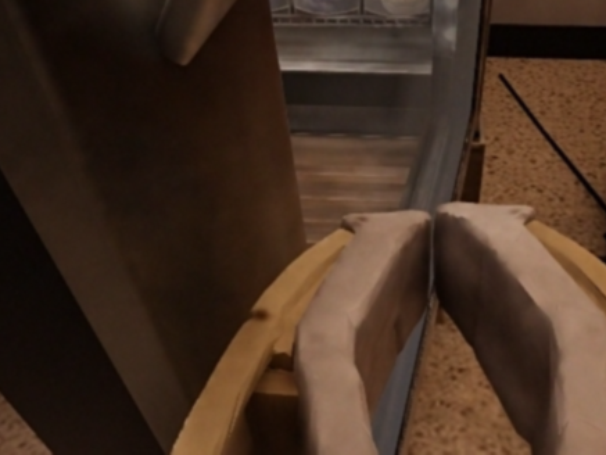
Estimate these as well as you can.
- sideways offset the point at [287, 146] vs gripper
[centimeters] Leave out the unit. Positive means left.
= +3.1
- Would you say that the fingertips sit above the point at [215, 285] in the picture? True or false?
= True.
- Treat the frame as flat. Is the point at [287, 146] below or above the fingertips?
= Above.
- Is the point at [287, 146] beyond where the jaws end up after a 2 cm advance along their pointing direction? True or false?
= False.
